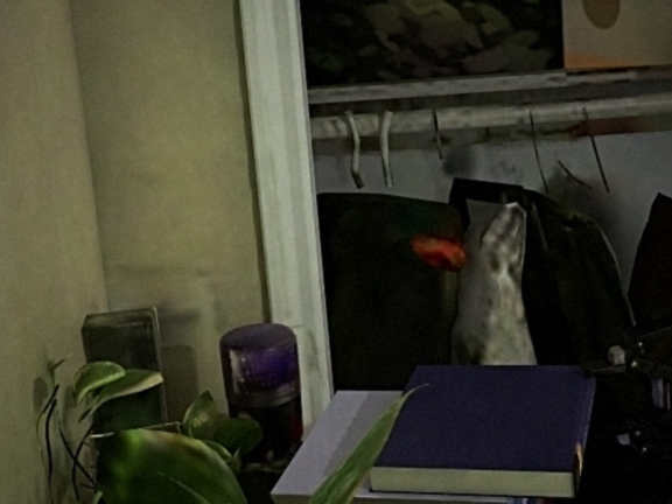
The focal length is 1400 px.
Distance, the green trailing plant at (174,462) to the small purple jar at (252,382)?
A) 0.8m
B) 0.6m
A) 0.8m
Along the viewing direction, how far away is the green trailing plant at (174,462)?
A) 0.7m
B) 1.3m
A) 0.7m
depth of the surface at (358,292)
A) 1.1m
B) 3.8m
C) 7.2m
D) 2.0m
D) 2.0m
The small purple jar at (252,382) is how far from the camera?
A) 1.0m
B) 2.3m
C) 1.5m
C) 1.5m
